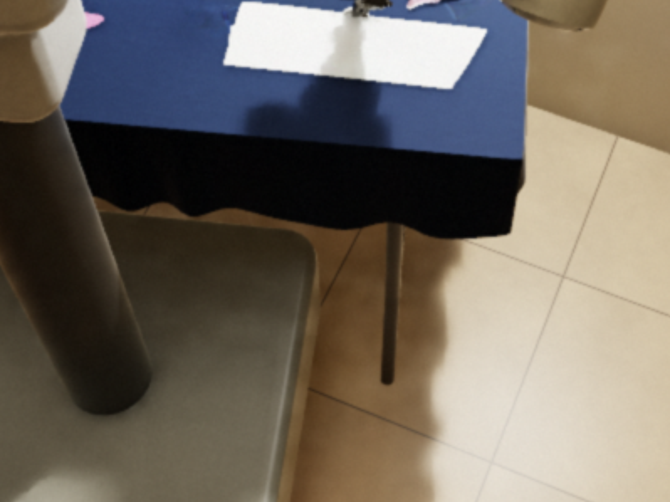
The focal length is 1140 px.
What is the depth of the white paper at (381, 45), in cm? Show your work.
Actual size: about 32.0 cm
Edge pixels: (230, 29), (473, 55)
Apparent size = sqrt((473 - 230)^2 + (55 - 29)^2) = 244 px
Distance from the camera = focal length * actual size / apparent size = 1140 * 32.0 / 244 = 149.5 cm
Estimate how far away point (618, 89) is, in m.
2.283
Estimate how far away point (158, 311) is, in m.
1.808
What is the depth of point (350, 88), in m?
1.454
